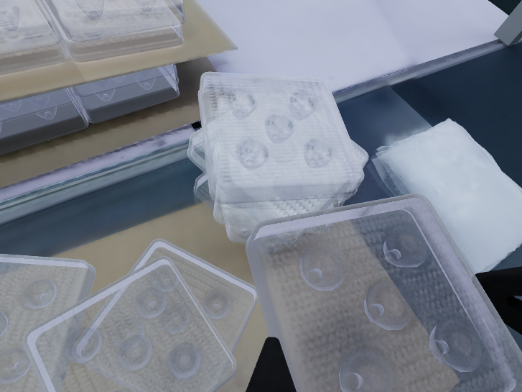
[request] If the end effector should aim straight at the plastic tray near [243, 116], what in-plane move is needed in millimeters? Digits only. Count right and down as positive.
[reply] (-20, -68)
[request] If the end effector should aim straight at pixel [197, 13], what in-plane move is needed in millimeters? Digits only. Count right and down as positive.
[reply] (-84, -144)
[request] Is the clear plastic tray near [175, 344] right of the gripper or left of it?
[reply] left
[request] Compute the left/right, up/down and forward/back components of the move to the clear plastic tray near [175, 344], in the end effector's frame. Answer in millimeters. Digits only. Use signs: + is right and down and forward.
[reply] (-66, 69, 59)
